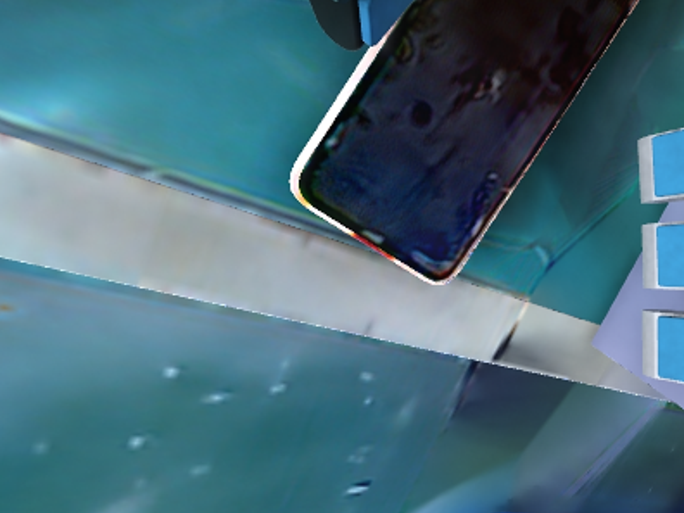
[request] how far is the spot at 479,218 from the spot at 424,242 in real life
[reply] Around 0.025 m.
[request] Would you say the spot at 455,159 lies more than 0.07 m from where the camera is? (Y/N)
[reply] Y.
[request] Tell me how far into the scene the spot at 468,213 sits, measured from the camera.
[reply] Somewhere near 0.156 m.
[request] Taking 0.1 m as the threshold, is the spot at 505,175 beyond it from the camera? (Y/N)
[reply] Y.
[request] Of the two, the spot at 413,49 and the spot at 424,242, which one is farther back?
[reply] The spot at 424,242 is further.
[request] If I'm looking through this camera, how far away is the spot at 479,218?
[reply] The spot at 479,218 sits about 0.158 m away.
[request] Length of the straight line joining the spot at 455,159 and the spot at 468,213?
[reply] Around 0.022 m.
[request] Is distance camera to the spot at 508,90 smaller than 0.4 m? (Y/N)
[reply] Y.
